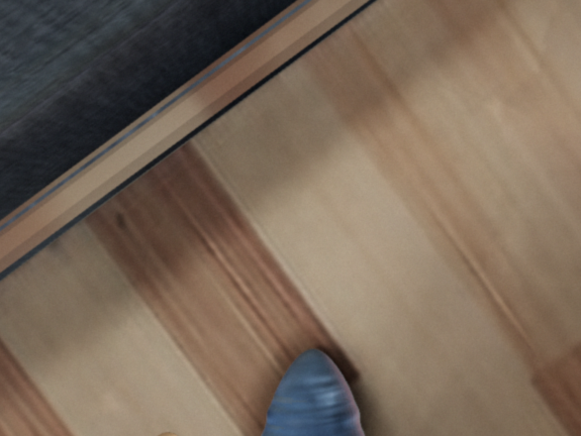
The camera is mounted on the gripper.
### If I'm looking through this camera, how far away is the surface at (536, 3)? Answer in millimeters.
~179 millimetres

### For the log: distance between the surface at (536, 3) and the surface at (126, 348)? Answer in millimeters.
~122 millimetres

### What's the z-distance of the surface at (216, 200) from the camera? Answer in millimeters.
~182 millimetres

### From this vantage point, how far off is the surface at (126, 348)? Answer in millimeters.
~183 millimetres

